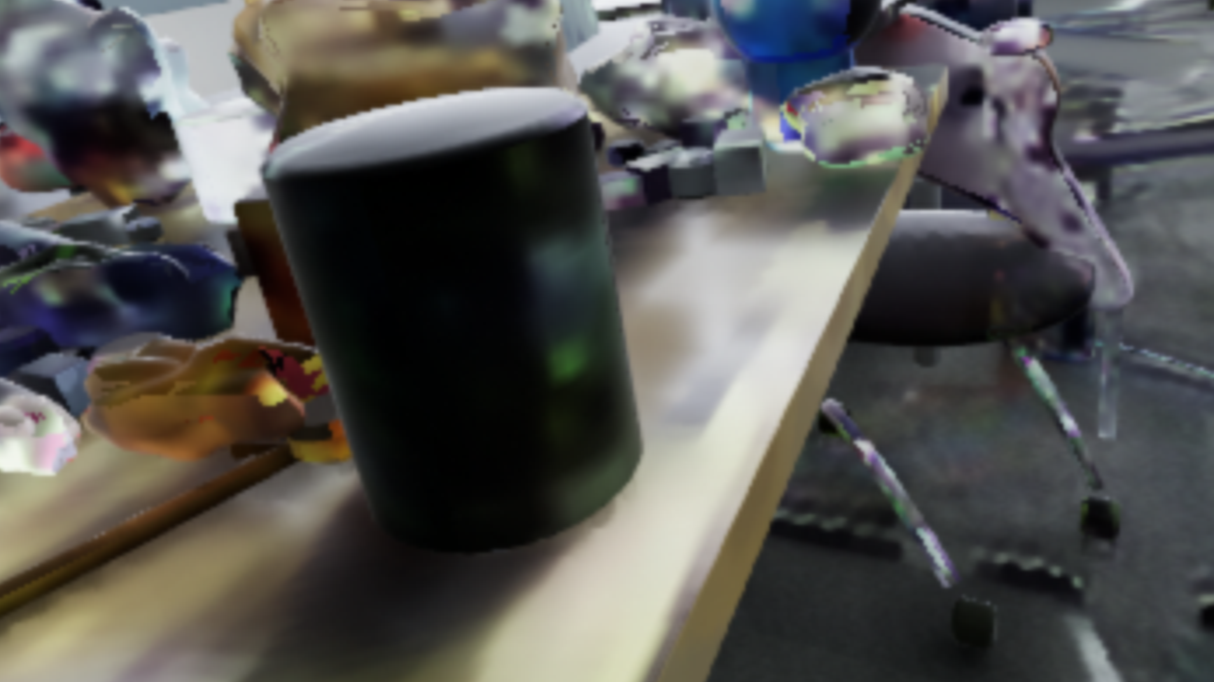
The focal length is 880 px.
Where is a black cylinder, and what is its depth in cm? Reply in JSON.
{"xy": [435, 386], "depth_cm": 18.8}
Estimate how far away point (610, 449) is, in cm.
21.3
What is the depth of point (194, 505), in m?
0.244
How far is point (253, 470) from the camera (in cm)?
25.6
